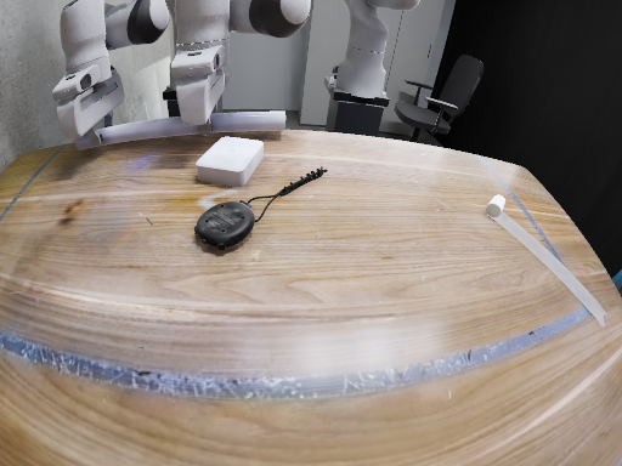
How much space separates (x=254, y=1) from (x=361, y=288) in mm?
408

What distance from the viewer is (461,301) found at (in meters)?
0.27

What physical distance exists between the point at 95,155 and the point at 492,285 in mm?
717

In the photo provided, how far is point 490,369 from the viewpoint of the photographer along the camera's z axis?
0.679ft

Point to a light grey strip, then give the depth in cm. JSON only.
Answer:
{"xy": [574, 285], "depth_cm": 29.5}

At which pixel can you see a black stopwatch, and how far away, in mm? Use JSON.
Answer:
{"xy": [238, 221], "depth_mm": 290}

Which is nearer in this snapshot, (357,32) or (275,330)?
(275,330)

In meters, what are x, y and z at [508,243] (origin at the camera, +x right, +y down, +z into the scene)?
(0.315, 0.016, 0.348)

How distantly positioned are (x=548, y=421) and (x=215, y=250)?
42.6cm

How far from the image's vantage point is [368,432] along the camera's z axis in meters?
0.17

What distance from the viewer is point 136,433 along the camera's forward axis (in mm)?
139

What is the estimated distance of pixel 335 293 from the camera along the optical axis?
262 millimetres

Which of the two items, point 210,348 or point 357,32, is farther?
point 357,32

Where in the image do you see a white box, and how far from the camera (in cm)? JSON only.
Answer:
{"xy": [237, 163], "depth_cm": 35.8}

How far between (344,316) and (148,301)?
0.634 feet

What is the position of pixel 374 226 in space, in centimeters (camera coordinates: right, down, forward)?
(8.2, -0.9, 33.7)

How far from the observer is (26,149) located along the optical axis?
0.43m

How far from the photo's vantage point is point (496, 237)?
354mm

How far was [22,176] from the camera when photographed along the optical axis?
345 millimetres
